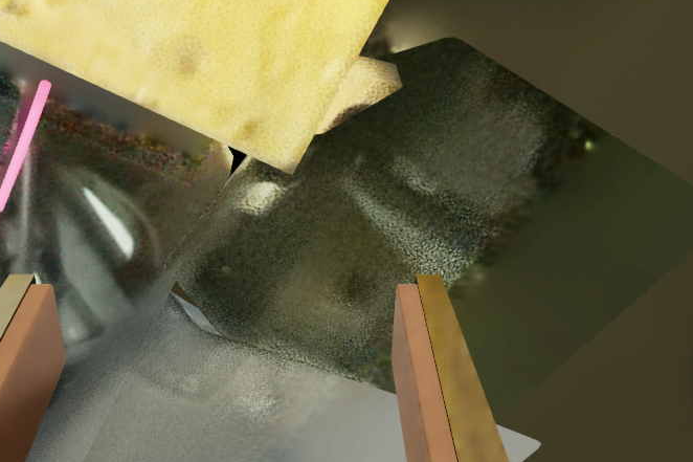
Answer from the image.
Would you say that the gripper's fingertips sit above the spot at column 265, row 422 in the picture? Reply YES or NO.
YES.
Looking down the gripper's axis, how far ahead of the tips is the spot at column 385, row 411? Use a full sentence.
Projected onto the approach axis, the distance from the fingertips to the spot at column 385, row 411 comes to 22.7 cm.
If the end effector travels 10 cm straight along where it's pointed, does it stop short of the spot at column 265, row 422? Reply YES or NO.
YES.
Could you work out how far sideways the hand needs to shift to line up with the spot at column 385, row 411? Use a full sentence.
The sideways correction needed to align the end effector with the spot at column 385, row 411 is 6.0 cm to the right.
